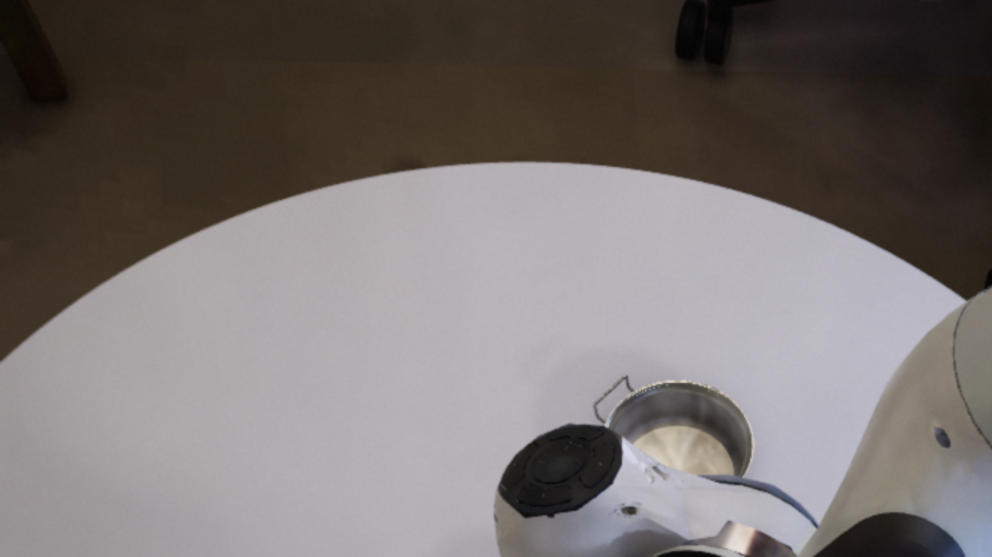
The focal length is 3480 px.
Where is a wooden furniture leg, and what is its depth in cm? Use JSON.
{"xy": [20, 30], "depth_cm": 330.4}
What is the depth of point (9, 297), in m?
3.285
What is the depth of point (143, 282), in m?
2.406
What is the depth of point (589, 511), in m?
1.826
